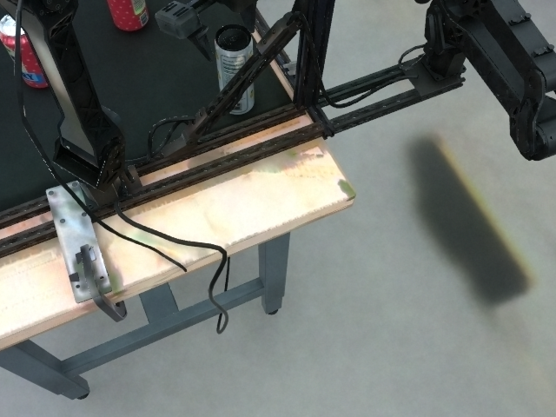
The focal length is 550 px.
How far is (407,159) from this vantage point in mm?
1913

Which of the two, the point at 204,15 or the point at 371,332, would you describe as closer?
the point at 204,15

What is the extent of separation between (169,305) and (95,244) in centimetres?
61.7

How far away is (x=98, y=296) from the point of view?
750 mm

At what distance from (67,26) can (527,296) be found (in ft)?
5.110

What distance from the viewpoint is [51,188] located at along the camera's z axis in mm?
846

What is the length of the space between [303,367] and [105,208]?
92.9 cm

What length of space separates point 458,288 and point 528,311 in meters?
0.217

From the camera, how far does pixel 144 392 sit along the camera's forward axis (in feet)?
5.020

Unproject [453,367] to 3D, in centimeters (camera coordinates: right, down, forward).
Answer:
(50.6, 46.1, 157.9)

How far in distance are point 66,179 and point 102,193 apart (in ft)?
0.381

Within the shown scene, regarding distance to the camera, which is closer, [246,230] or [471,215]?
[246,230]

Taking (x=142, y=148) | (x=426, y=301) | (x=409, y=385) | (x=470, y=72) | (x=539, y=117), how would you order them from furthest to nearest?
(x=470, y=72) > (x=426, y=301) > (x=409, y=385) > (x=142, y=148) > (x=539, y=117)

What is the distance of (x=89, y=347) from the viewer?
1.584m

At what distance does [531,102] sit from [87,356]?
3.631 ft

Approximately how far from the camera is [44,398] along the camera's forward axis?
1.517m

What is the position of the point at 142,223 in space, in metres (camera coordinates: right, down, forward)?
(-0.211, 0.024, 0.848)

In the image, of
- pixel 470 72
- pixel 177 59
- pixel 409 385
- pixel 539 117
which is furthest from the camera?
pixel 470 72

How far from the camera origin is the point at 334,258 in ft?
5.681

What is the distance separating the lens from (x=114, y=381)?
1.541 metres

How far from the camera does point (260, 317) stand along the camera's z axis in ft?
5.371

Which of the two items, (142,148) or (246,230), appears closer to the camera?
(246,230)

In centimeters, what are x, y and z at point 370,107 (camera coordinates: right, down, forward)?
(15.9, -17.4, 93.9)
